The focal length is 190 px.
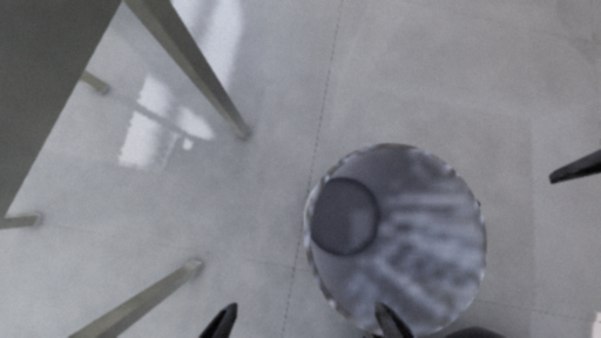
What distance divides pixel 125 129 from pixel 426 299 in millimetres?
691

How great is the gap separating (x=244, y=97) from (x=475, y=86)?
2.144 ft

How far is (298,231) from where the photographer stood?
46.0 cm

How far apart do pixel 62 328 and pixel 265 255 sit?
1.450 ft

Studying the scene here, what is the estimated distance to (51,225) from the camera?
43.0cm

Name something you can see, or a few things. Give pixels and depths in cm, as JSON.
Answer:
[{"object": "grey trash bin", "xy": [417, 218], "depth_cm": 34.3}]

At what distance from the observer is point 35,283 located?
412mm

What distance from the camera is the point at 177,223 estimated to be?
44.7 cm

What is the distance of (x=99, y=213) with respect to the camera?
440 mm

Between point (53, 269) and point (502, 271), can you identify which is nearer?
point (53, 269)

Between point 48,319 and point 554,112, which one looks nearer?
point 48,319

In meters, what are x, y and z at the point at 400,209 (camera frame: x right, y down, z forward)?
(0.203, 0.082, 0.387)

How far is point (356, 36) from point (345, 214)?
499 millimetres

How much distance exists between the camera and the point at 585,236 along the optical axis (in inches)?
19.73

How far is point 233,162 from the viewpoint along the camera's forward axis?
47.5 centimetres

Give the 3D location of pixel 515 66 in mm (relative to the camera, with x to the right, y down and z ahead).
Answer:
(638, -304, 567)

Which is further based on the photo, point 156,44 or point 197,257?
point 156,44

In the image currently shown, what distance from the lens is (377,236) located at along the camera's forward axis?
1.490ft
